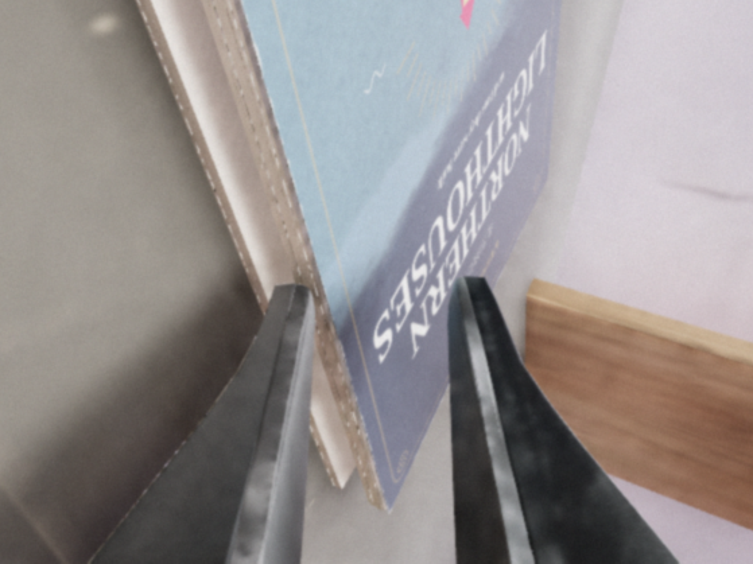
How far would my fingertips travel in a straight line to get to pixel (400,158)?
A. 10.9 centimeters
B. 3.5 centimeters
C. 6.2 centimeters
B.

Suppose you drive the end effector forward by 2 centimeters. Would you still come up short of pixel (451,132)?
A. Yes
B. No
A.

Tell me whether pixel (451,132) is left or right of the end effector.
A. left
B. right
B.

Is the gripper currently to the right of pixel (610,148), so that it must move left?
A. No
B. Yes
A.

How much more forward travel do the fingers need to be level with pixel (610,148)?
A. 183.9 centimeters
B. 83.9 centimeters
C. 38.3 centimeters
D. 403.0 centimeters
C.

